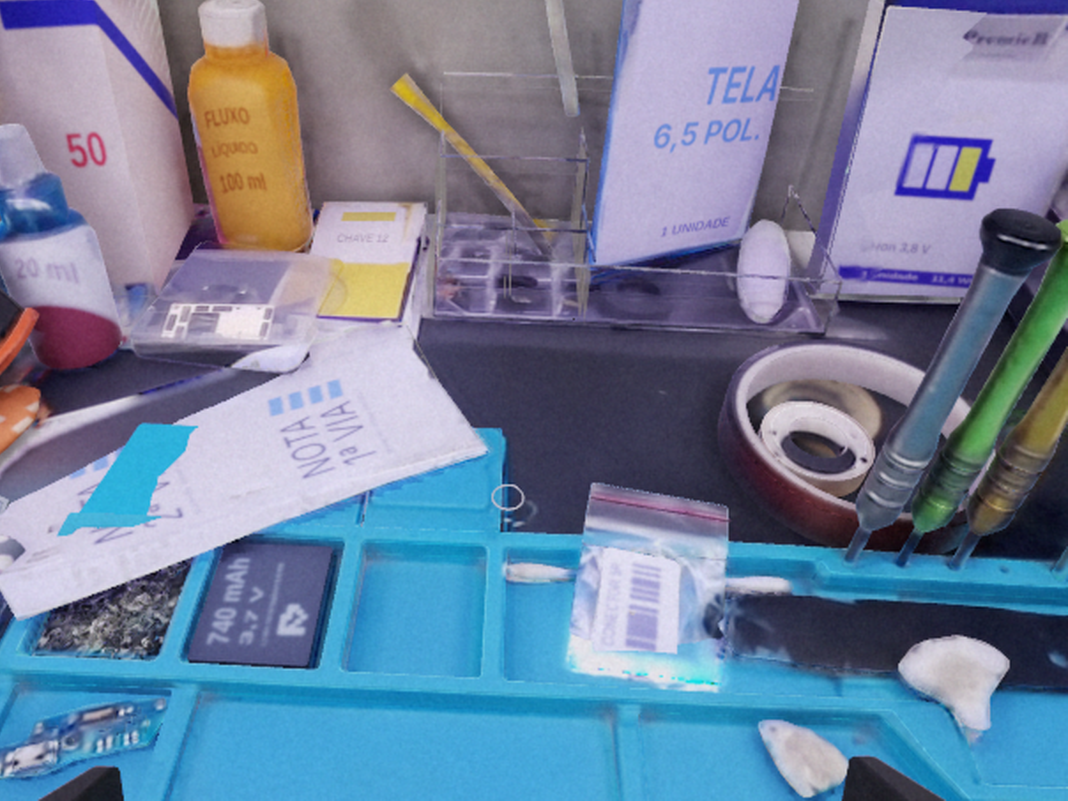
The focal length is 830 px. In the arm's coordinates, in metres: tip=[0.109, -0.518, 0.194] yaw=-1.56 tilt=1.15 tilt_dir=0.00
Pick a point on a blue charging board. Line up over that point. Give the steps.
Blue charging board: pixel (98, 720)
Spot straight below the gripper: below the image
Error right in the image ≈ -0.093 m
Error up in the image ≈ 0.055 m
Image right, in the arm's axes = (cos(yaw), sin(yaw)) = (cos(-1.56), sin(-1.56)) = (0.011, -1.000)
Image up, in the arm's axes = (-sin(yaw), cos(yaw)) = (1.000, 0.011)
Move = error right × image right + error up × image up = -0.093 × (0.011, -1.000) + 0.055 × (1.000, 0.011) = (0.054, 0.094) m
New position = tip + move = (0.109, -0.518) + (0.054, 0.094) = (0.163, -0.424) m
Length of the move = √(0.054² + 0.094²) = 0.108 m
Lined up already (within 0.02 m)? 0.108 ≥ 0.02, so no
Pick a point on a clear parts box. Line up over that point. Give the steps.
Clear parts box: pixel (211, 310)
Spot straight below the gripper: below the image
Error right in the image ≈ -0.109 m
Error up in the image ≈ 0.217 m
Image right, in the arm's axes = (cos(yaw), sin(yaw)) = (cos(-1.56), sin(-1.56)) = (0.011, -1.000)
Image up, in the arm's axes = (-sin(yaw), cos(yaw)) = (1.000, 0.011)
Move = error right × image right + error up × image up = -0.109 × (0.011, -1.000) + 0.217 × (1.000, 0.011) = (0.216, 0.111) m
New position = tip + move = (0.109, -0.518) + (0.216, 0.111) = (0.325, -0.407) m
Length of the move = √(0.216² + 0.111²) = 0.243 m
Lined up already (within 0.02 m)? 0.243 ≥ 0.02, so no
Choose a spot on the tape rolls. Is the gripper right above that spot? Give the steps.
Tape rolls: pixel (778, 495)
Spot straight below the gripper: below the image
Error right in the image ≈ 0.092 m
Error up in the image ≈ 0.130 m
Image right, in the arm's axes = (cos(yaw), sin(yaw)) = (cos(-1.56), sin(-1.56)) = (0.011, -1.000)
Image up, in the arm's axes = (-sin(yaw), cos(yaw)) = (1.000, 0.011)
Move = error right × image right + error up × image up = 0.092 × (0.011, -1.000) + 0.130 × (1.000, 0.011) = (0.131, -0.091) m
New position = tip + move = (0.109, -0.518) + (0.131, -0.091) = (0.240, -0.609) m
Length of the move = √(0.131² + (-0.091)²) = 0.160 m
Lined up (within 0.02 m)? 0.160 ≥ 0.02, so no
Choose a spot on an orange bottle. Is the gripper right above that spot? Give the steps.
Orange bottle: pixel (244, 200)
Spot straight below the gripper: below the image
Error right in the image ≈ -0.103 m
Error up in the image ≈ 0.263 m
Image right, in the arm's axes = (cos(yaw), sin(yaw)) = (cos(-1.56), sin(-1.56)) = (0.011, -1.000)
Image up, in the arm's axes = (-sin(yaw), cos(yaw)) = (1.000, 0.011)
Move = error right × image right + error up × image up = -0.103 × (0.011, -1.000) + 0.263 × (1.000, 0.011) = (0.262, 0.106) m
New position = tip + move = (0.109, -0.518) + (0.262, 0.106) = (0.371, -0.412) m
Length of the move = √(0.262² + 0.106²) = 0.283 m
Lined up (within 0.02 m)? 0.283 ≥ 0.02, so no
